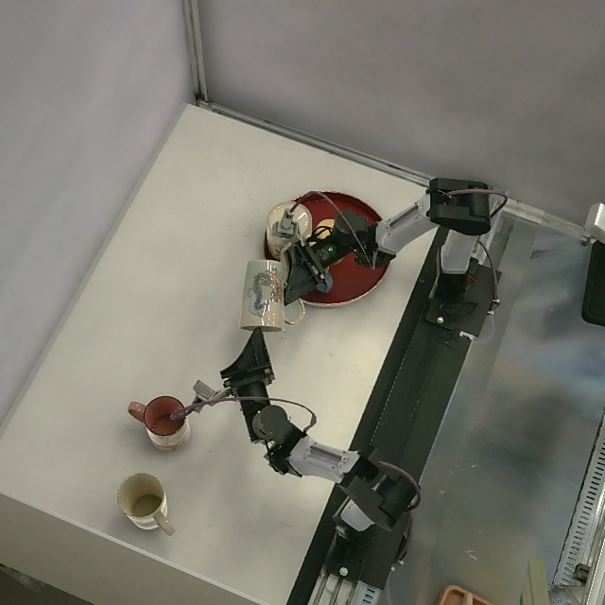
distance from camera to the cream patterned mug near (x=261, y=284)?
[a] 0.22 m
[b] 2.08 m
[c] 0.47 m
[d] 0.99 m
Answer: b
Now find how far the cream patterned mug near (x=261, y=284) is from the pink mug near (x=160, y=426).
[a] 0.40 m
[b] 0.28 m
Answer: a
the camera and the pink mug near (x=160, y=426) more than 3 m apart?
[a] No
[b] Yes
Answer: a
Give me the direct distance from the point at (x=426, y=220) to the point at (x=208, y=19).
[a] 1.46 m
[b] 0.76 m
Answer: b
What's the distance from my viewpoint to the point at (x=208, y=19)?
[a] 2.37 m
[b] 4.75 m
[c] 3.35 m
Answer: a
